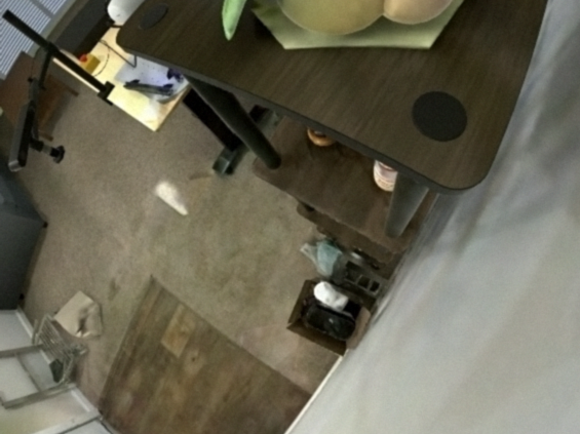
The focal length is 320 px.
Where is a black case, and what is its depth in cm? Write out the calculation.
Position in the image: (325, 321)
Opposite edges: (304, 310), (353, 329)
Span in the image = sqrt((353 - 304)**2 + (329 - 310)**2) = 53 px
Physical span ~ 21.9 cm
Depth = focal length * physical span / span in the image = 320 * 21.9 / 53 = 132.2 cm
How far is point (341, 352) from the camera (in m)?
1.277
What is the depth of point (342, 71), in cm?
15.6
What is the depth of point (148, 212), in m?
1.722
